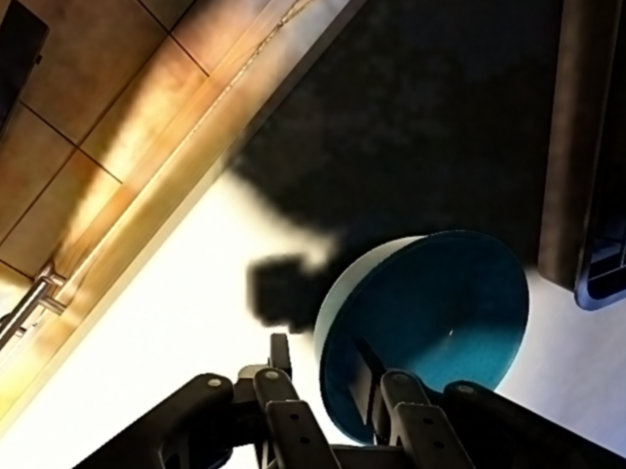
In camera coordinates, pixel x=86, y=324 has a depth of seventeen centimetres.
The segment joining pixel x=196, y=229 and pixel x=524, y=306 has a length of seventeen centimetres.
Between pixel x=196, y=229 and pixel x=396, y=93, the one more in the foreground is pixel x=196, y=229.
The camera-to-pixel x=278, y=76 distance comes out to twenty-four centimetres.
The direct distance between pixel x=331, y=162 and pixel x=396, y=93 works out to four centimetres.
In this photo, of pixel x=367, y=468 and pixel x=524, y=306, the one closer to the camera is pixel x=367, y=468.
